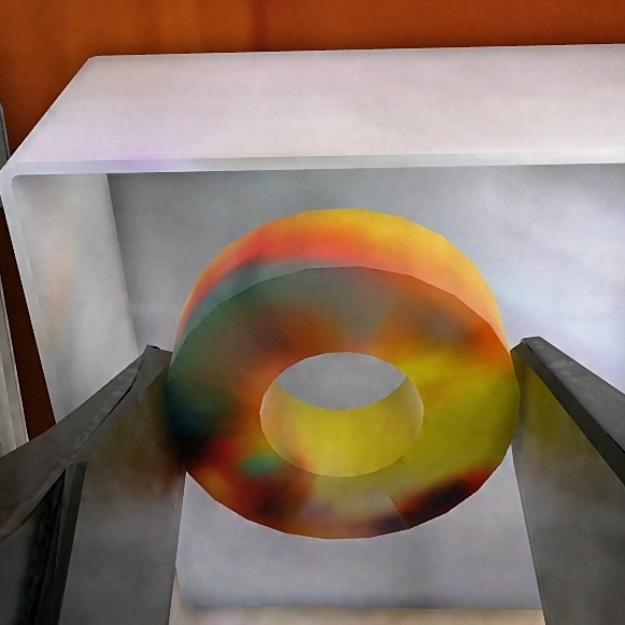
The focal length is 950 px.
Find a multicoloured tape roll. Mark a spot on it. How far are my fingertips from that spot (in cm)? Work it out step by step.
Where the fingertips would meet: pixel (339, 338), depth ≈ 14.3 cm
Multicoloured tape roll: pixel (353, 493), depth ≈ 14.7 cm
Ahead = object depth - fingertip depth = 14.7 - 14.3 = 0.4 cm
Right of the fingertips ≈ 0.2 cm
Down from the fingertips ≈ 2.4 cm
Straight-line distance = √(ahead² + right² + down²) = √(0.4² + 0.2² + 2.4²) = 2.4 cm
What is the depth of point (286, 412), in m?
0.152
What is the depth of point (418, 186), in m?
0.175
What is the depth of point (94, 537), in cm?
9.6
